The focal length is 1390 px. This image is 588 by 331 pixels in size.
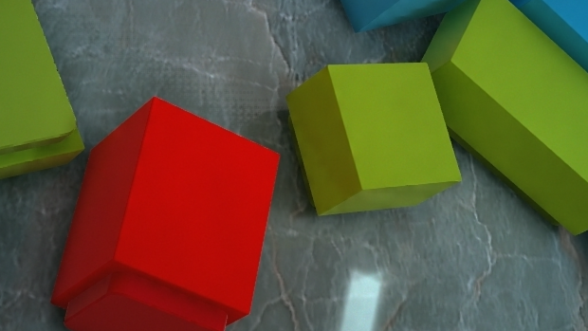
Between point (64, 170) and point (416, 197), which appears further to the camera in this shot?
point (416, 197)

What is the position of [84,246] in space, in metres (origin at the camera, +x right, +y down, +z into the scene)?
(-0.043, 0.017, 0.289)

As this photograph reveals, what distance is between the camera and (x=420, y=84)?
0.343 m

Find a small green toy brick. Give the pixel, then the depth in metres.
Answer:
[377,162], 0.326 metres

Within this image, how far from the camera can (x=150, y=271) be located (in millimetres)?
274

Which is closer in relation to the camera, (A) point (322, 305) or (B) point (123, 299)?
(B) point (123, 299)

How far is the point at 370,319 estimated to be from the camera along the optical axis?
339 millimetres

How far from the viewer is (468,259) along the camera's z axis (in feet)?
1.194

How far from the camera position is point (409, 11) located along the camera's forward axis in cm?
37.2

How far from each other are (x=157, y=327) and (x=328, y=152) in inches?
2.73

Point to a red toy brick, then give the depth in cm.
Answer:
(165,282), 27.6 cm

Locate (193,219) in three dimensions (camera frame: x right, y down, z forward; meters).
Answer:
(-0.020, 0.011, 0.284)

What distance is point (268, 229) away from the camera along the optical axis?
0.332m

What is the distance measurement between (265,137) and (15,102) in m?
0.072

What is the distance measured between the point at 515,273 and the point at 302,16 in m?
0.089

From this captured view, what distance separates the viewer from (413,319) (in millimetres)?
347

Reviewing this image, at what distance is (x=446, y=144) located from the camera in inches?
13.41

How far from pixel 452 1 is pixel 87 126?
118mm

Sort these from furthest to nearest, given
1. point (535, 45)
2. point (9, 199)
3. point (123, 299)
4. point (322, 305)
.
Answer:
point (535, 45) → point (322, 305) → point (9, 199) → point (123, 299)
